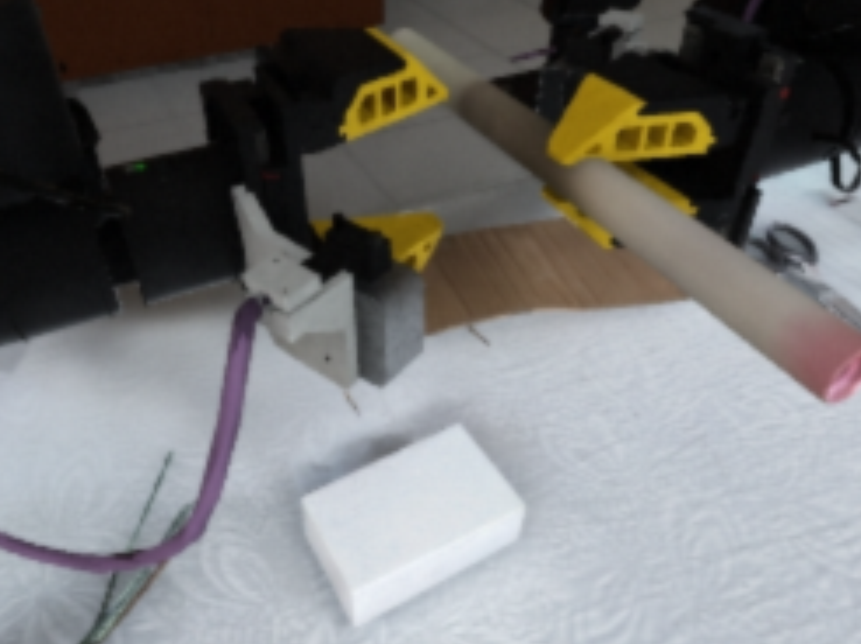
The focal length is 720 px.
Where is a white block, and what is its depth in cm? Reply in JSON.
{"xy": [414, 516], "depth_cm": 35.7}
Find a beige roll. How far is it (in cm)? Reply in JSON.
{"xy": [792, 337], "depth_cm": 22.5}
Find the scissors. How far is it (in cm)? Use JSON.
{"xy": [813, 274], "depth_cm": 54.5}
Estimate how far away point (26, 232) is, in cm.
25.3
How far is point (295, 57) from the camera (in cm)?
28.6
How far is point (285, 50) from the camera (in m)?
0.296
